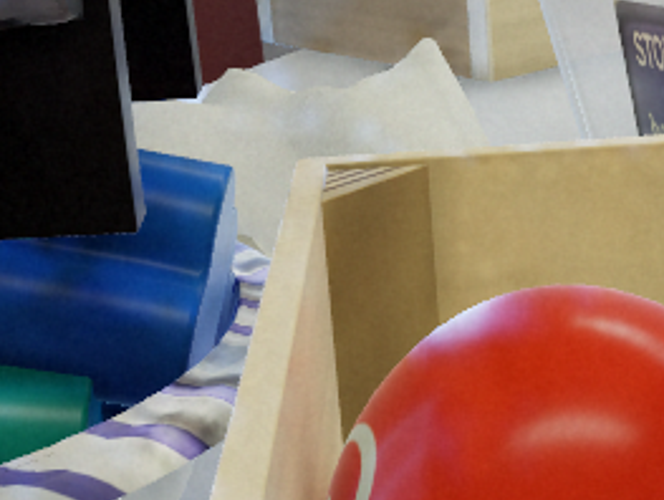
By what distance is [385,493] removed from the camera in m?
0.17

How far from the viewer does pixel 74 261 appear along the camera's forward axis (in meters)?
0.24

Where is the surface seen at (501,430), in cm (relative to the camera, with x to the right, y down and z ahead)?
(1.6, 1.7, 16.0)

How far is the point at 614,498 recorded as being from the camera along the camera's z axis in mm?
155

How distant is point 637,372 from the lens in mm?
160

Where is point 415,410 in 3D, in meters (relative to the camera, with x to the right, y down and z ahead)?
(0.008, 0.016, 0.168)

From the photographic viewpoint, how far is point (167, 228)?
0.792 feet

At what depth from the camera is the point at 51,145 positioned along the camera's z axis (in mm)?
208

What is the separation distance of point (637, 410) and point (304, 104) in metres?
0.24

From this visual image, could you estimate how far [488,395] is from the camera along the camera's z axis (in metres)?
0.16

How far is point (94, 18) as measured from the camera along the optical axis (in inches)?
7.98

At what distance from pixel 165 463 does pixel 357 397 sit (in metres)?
0.03

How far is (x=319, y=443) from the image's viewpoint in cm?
19.4

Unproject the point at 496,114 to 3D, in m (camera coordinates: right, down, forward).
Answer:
(0.051, -0.042, 0.535)
